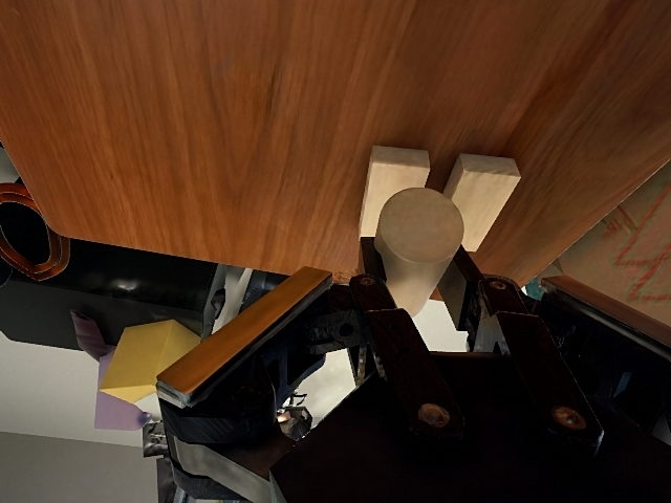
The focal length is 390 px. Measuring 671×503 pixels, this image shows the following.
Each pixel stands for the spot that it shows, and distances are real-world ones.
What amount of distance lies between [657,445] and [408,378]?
0.164 feet

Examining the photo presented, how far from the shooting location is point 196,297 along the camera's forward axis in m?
1.078

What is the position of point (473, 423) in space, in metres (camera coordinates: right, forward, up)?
(0.028, 0.078, -0.034)

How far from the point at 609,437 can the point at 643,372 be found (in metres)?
0.033

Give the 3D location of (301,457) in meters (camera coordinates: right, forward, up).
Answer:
(-0.006, 0.072, -0.038)

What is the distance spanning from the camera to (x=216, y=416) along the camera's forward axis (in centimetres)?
7.6

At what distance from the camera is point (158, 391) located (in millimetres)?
78

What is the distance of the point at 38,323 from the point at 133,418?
0.410m

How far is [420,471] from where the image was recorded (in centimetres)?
6.8

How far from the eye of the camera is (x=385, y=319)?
99 millimetres

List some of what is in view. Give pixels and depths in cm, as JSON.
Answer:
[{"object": "tall wooden cylinder", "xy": [416, 254], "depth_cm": 13.9}]

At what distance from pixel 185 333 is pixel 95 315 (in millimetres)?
257

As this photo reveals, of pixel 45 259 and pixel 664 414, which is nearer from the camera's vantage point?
pixel 664 414

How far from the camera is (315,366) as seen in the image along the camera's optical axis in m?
0.123

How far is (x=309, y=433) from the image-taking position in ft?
0.254

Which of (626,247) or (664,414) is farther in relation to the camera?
(626,247)

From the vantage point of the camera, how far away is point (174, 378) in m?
0.078

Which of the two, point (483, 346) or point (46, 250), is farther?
point (46, 250)
